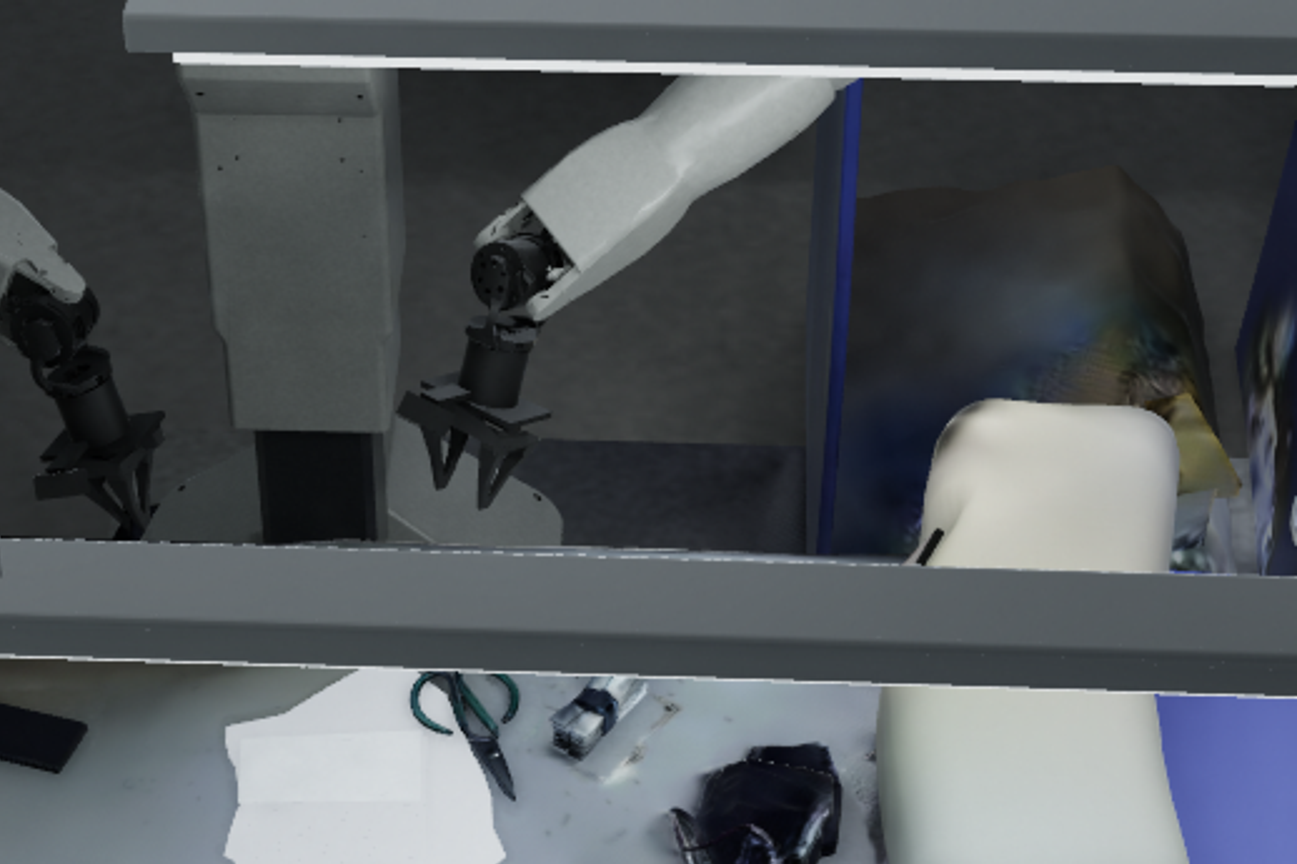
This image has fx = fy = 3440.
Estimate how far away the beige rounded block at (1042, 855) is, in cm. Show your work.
True span ≈ 25.2 cm
Edge pixels: (886, 855), (1186, 855)
Span in pixels = 1186 − 886 = 300 px
Depth = focal length × true span / span in pixels = 3440 × 25.2 / 300 = 289.0 cm
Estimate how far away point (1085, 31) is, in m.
2.367
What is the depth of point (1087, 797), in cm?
279.6
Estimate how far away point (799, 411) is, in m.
4.732
